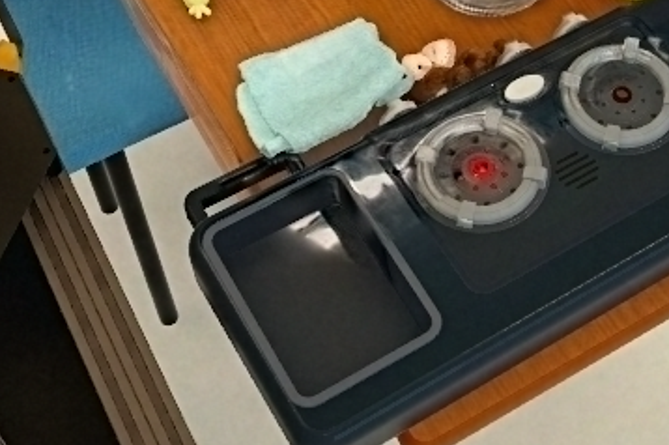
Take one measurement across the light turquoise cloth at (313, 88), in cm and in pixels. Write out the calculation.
True size ≈ 11.5 cm
Edges: (243, 119), (395, 53)
Size in the image = √((395 − 243)² + (119 − 53)²) = 166 px
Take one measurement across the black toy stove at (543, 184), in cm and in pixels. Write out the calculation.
True size ≈ 18.1 cm
Edges: (480, 75), (615, 306)
Size in the image = √((615 − 480)² + (306 − 75)²) = 268 px
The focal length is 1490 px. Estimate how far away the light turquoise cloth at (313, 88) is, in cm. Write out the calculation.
Distance from the camera = focal length × true size / size in the image = 1490 × 11.5 / 166 = 103.2 cm
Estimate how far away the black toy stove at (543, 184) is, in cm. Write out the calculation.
Distance from the camera = focal length × true size / size in the image = 1490 × 18.1 / 268 = 100.6 cm
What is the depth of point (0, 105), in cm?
101.8
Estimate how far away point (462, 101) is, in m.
1.002
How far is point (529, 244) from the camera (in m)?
0.940
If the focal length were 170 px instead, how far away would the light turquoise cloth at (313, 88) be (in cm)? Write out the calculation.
Distance from the camera = focal length × true size / size in the image = 170 × 11.5 / 166 = 11.8 cm
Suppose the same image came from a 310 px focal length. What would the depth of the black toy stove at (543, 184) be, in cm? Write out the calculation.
Distance from the camera = focal length × true size / size in the image = 310 × 18.1 / 268 = 20.9 cm
